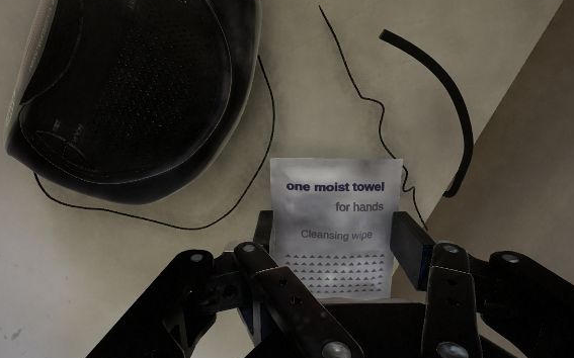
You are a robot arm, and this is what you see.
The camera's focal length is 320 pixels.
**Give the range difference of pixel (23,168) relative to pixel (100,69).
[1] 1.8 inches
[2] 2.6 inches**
2

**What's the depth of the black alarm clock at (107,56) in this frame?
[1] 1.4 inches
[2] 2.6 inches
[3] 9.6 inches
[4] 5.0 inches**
4

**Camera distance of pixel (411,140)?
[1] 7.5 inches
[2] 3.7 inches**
1

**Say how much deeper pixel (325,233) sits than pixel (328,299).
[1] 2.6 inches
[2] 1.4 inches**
1

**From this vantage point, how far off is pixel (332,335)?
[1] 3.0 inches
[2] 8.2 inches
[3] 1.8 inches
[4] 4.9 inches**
1

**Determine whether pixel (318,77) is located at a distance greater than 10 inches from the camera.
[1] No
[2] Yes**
1

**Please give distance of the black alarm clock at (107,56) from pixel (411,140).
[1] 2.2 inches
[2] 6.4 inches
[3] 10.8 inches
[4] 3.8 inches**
2

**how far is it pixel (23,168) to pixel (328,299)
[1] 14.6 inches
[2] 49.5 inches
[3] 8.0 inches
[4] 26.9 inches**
3

